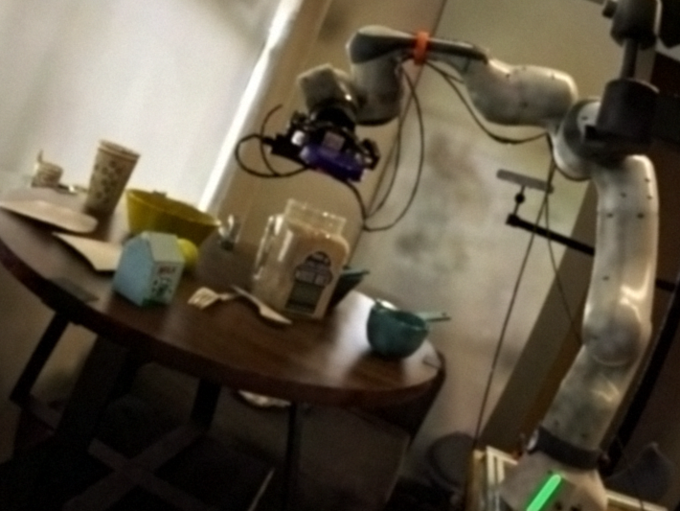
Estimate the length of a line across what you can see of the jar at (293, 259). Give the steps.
Actual size ≈ 12.4 cm
Edge pixels: (259, 247), (338, 276)
Size in pixels = sqrt((338 - 259)^2 + (276 - 247)^2) = 84 px
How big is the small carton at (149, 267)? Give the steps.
Actual size ≈ 8.1 cm
Edge pixels: (138, 304), (160, 233)
Size in pixels = sqrt((160 - 138)^2 + (304 - 233)^2) = 74 px
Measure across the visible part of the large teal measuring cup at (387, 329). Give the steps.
Actual size ≈ 8.4 cm
Edge pixels: (366, 319), (420, 347)
Size in pixels = sqrt((420 - 366)^2 + (347 - 319)^2) = 61 px
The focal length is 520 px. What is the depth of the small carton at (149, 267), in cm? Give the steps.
Distance = focal length * actual size / size in pixels = 520 * 8.1 / 74 = 56.9 cm
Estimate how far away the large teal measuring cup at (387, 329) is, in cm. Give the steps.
Distance = focal length * actual size / size in pixels = 520 * 8.4 / 61 = 71.6 cm
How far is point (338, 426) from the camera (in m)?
1.84
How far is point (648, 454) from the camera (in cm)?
155.4
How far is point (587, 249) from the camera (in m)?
1.29
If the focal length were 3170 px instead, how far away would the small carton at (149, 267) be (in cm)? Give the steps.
Distance = focal length * actual size / size in pixels = 3170 * 8.1 / 74 = 347.0 cm
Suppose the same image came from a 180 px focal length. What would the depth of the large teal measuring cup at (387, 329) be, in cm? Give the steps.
Distance = focal length * actual size / size in pixels = 180 * 8.4 / 61 = 24.8 cm
